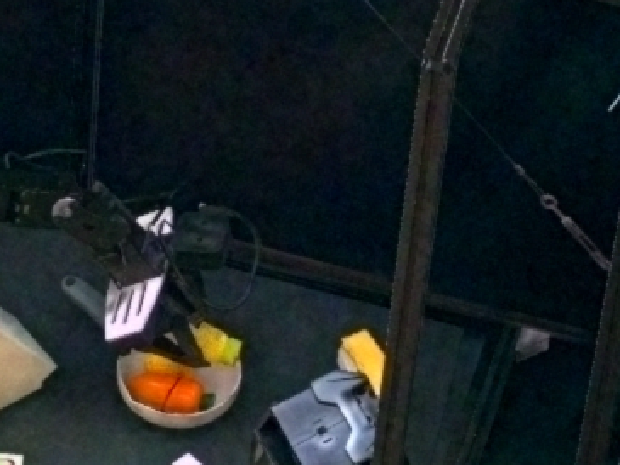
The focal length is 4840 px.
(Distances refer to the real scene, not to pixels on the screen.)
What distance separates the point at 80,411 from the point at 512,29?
1.828 feet

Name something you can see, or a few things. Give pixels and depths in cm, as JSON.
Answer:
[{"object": "yellow corn", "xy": [228, 355], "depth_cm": 447.7}]

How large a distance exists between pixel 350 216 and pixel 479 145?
0.596 ft

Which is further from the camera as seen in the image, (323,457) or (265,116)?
(265,116)

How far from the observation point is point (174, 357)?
14.629 ft

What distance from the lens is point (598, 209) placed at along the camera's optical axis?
4457mm

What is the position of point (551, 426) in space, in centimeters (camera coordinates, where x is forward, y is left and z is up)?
(452.7, -22.6, -18.2)

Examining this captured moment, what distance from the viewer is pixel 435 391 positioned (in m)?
4.54

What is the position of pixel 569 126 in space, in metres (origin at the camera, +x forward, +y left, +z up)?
(4.385, -0.236, 0.096)

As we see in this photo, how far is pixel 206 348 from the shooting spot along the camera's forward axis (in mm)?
4473

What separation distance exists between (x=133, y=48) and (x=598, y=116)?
1.447ft

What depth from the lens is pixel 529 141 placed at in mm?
4415

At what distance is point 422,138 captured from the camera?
3126 mm

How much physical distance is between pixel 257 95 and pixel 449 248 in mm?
244

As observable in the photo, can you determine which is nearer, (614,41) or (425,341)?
(614,41)

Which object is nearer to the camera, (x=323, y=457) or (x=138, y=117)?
(x=323, y=457)

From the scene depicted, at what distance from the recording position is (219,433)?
4.49 m

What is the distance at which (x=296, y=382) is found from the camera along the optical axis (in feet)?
14.89
